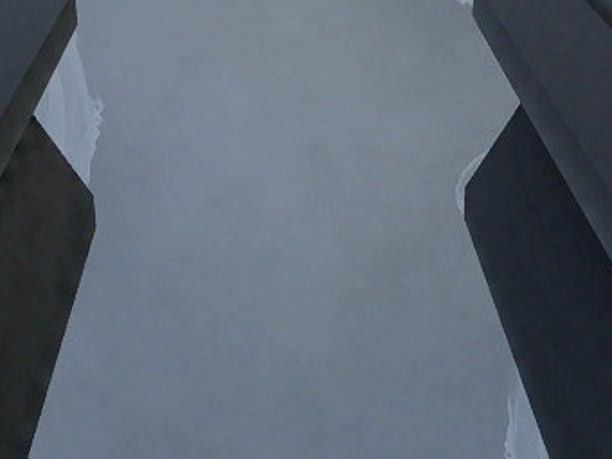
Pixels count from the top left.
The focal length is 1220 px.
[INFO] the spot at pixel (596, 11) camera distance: 91 mm
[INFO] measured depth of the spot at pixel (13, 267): 86 mm
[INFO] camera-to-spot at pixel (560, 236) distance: 86 mm
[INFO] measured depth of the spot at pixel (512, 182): 98 mm
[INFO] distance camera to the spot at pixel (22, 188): 94 mm
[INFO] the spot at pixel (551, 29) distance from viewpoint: 87 mm
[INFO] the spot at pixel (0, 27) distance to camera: 89 mm
